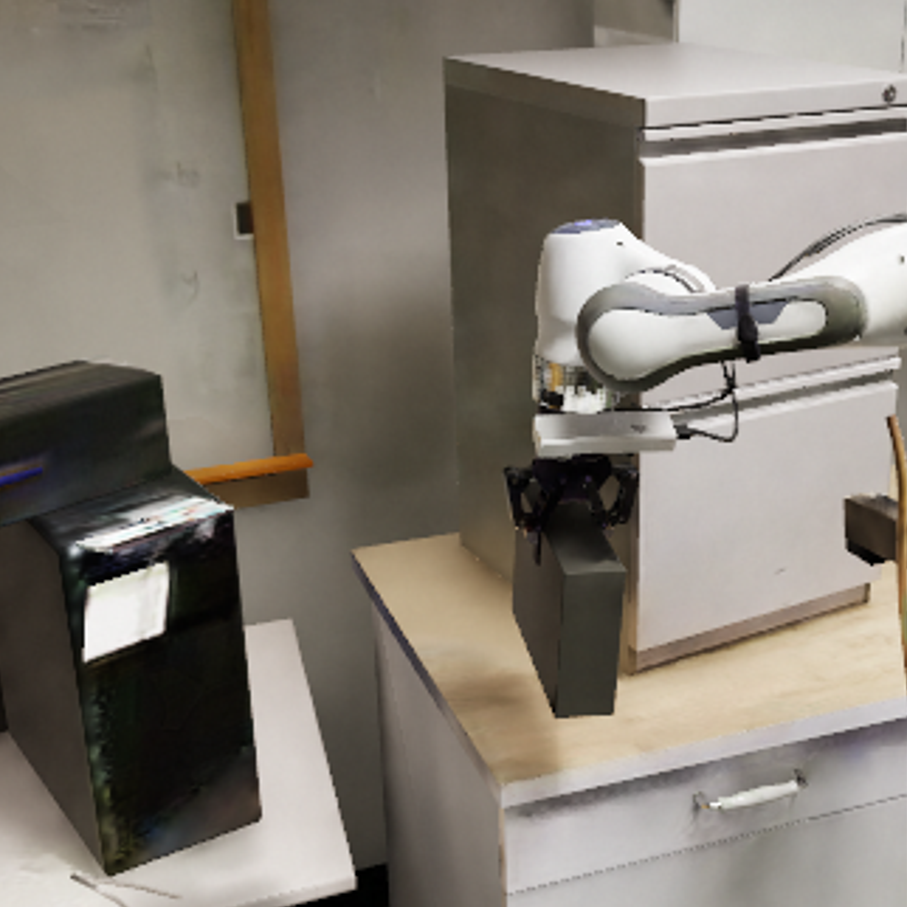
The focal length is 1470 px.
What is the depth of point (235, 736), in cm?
179.7
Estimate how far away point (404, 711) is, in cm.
200.9
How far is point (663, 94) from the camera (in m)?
1.521
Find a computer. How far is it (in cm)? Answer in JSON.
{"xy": [119, 761], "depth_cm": 171.2}
